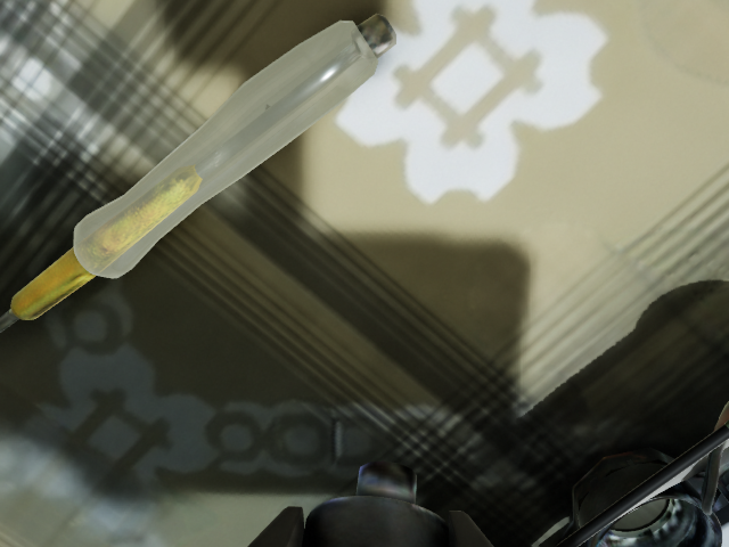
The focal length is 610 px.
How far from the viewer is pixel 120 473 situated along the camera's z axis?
16.5 cm

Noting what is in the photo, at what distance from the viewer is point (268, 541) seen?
92 millimetres

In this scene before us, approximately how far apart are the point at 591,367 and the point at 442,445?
0.042 m

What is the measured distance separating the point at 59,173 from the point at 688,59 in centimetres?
13.7

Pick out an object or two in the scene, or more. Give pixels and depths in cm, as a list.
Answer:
- screwdriver (262, 123): 12.0 cm

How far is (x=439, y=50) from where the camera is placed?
0.416ft

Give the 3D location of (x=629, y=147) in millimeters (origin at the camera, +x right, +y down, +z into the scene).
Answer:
(57, -27, 131)

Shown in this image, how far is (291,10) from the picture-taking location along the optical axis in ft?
0.412

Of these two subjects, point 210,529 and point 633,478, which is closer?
point 633,478

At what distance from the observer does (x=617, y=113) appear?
129mm

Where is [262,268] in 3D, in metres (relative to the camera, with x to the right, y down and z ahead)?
(-0.024, -0.001, 0.144)

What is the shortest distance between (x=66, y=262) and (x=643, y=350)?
0.134 metres

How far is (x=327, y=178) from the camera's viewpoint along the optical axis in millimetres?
137

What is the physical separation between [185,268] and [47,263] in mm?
33

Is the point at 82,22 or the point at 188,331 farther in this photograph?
the point at 188,331

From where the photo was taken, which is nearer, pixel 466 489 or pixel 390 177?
pixel 390 177

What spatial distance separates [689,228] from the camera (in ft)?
0.448

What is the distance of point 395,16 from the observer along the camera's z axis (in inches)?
4.93
